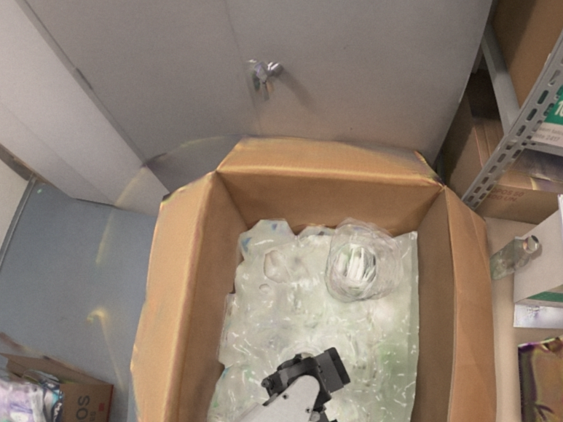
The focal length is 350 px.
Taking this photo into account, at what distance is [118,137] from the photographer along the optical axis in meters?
0.973

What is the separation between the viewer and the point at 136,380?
569 mm

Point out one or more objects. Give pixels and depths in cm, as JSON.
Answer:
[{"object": "clear bottle", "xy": [501, 268], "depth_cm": 61.7}, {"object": "filled clear bag", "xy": [346, 269], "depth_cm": 67.0}]

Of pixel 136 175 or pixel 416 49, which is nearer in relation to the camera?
pixel 416 49

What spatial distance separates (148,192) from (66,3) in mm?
943

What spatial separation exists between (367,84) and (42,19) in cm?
68.7

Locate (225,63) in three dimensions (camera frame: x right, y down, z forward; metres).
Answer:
(-0.105, -0.286, 0.621)

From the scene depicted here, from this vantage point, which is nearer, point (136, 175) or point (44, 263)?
point (136, 175)

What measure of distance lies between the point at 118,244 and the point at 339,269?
4.448 ft

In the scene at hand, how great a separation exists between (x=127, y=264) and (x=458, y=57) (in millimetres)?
1611

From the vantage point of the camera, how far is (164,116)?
0.820m

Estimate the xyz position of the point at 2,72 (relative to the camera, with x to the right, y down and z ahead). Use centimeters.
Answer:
(-79.9, -41.4, 71.3)

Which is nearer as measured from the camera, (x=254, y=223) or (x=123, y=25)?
(x=123, y=25)

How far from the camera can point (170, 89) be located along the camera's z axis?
2.355 ft

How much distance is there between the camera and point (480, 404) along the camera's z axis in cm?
47.7

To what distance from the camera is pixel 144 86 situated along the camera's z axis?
721mm

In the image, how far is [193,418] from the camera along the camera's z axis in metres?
0.505

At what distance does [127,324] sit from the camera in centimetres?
145.1
